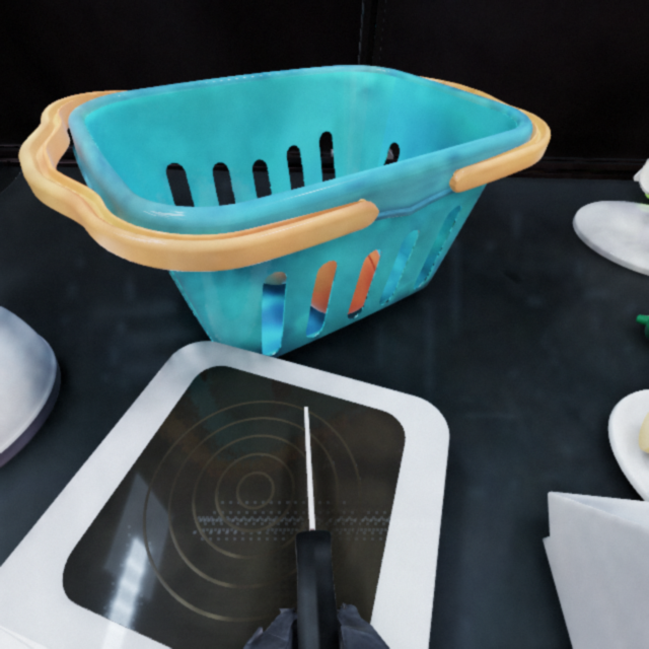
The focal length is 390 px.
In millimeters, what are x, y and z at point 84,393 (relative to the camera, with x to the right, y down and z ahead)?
(-146, 42, 237)

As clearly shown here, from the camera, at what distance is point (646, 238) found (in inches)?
13.84

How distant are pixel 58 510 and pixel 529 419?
9.57 inches

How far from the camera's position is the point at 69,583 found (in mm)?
140

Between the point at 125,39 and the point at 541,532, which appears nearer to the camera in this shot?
the point at 541,532

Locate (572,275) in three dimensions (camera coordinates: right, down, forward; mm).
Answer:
(215, -43, 338)

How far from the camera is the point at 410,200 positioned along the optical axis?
0.185 meters

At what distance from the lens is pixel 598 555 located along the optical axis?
14.4 centimetres

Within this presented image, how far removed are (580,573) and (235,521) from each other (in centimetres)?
13.7

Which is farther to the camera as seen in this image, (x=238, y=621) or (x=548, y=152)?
(x=548, y=152)

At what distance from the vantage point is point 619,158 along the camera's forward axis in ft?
1.584

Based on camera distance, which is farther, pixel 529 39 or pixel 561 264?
pixel 529 39

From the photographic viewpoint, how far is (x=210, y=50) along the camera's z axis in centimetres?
40.5

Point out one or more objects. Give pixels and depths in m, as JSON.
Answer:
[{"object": "knife", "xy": [311, 609], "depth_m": 0.109}, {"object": "blue basket", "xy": [220, 241], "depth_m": 0.136}]

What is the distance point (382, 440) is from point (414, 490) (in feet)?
0.084

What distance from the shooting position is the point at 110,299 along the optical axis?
299mm

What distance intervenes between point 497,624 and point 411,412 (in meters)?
0.092

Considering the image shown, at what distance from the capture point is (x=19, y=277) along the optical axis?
31.5 cm
